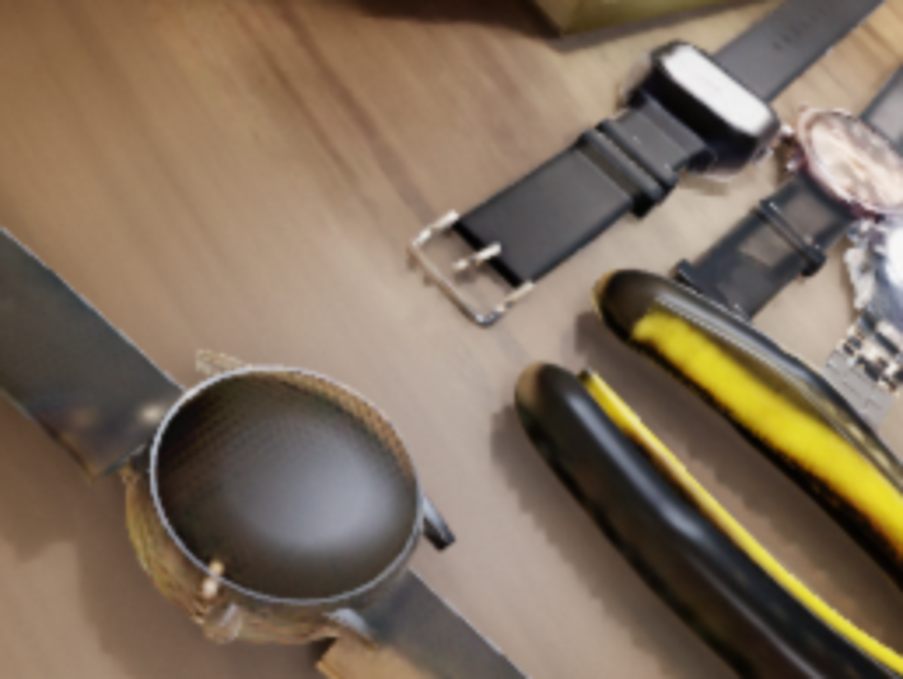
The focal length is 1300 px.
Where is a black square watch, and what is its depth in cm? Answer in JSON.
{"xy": [733, 99], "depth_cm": 33.7}
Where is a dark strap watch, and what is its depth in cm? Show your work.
Pixel: (274, 512)
Edge pixels: (140, 561), (313, 371)
Size in the image = √((313 − 140)² + (561 − 371)²) = 257 px
Physical size ≈ 4.1 cm
Depth = focal length × physical size / size in the image = 1300 × 4.1 / 257 = 20.7 cm
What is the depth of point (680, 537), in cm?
22.6
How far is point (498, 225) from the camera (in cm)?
27.5
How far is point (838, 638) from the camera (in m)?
0.23
